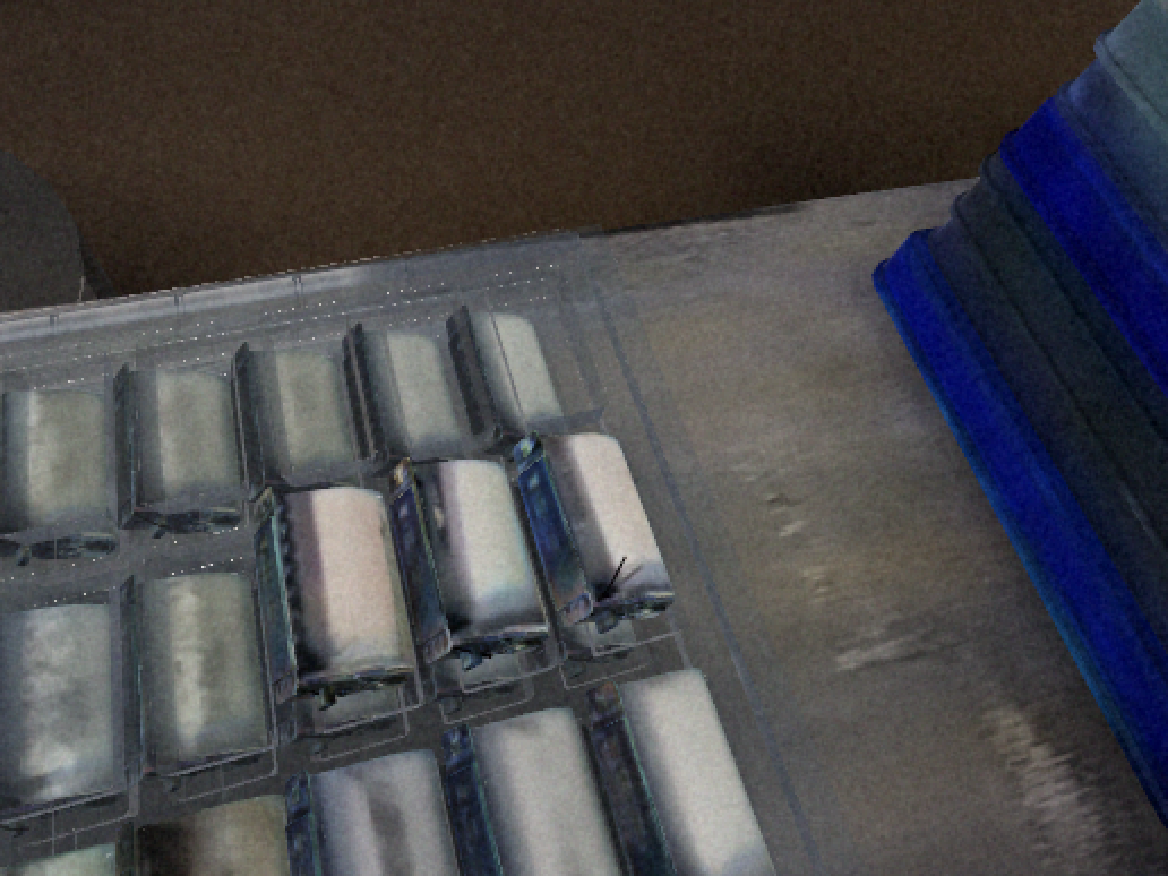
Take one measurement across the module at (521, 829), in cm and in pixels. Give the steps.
Real size ~ 4.7 cm
Endpoints: (457, 843), (601, 813)
Size in the image = sqrt((601 - 457)**2 + (843 - 813)**2) = 147 px
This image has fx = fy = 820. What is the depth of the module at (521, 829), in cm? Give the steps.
Depth = focal length * real size / size in the image = 820 * 4.7 / 147 = 26.2 cm
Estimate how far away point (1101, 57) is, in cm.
31.8
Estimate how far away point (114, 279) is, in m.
1.292
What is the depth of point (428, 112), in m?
1.555
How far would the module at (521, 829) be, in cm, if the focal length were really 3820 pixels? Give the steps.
Depth = focal length * real size / size in the image = 3820 * 4.7 / 147 = 122.1 cm
